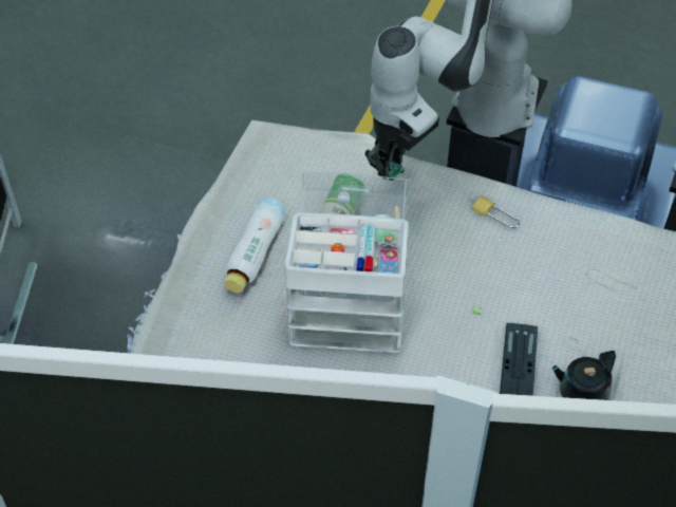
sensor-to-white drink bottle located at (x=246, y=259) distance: 2.42 m.
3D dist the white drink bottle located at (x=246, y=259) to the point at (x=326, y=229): 0.23 m.
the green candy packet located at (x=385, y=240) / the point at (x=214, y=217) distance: 0.46 m.
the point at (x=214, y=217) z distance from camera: 2.56 m.
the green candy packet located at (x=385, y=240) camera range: 2.26 m.
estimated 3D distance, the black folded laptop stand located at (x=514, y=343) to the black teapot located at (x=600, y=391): 0.19 m.
